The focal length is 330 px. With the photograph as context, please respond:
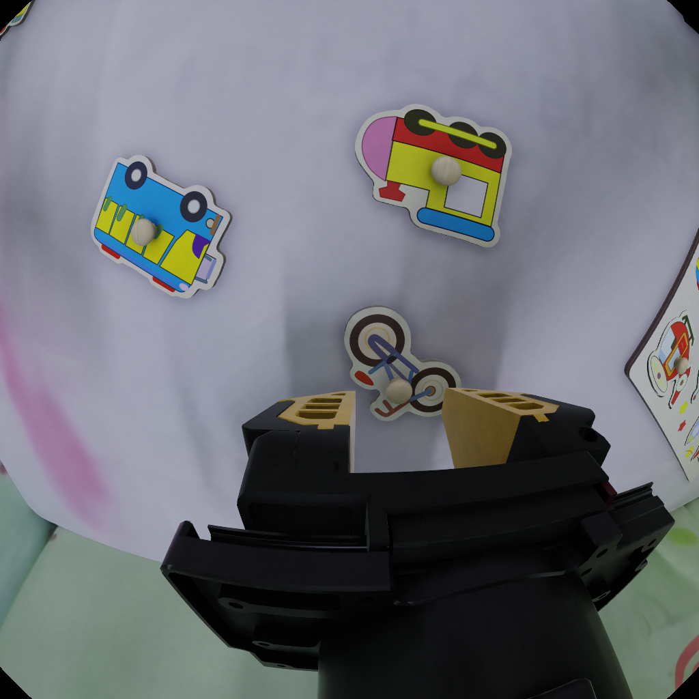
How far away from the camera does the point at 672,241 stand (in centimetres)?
12.8

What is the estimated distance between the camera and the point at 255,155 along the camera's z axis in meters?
0.120

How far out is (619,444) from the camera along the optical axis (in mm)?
185

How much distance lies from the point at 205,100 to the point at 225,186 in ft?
0.153

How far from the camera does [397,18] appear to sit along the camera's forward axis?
9.3 cm

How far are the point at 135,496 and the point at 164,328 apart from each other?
155 mm

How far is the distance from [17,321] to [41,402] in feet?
0.216

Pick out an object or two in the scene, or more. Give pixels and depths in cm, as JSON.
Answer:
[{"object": "vehicle knob puzzle board", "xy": [682, 411], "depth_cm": 17.2}]

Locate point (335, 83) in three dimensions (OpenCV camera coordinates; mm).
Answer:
(-6, -115, 108)

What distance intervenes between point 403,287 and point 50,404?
260 mm

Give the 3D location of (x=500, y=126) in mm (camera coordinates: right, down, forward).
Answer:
(69, -102, 114)

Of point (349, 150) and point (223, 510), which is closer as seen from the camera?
point (349, 150)

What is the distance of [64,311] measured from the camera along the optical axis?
14.4cm

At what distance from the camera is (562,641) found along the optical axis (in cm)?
2.4

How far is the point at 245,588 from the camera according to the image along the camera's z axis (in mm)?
39

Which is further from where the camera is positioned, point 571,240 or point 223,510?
point 223,510

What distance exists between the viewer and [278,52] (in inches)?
3.96
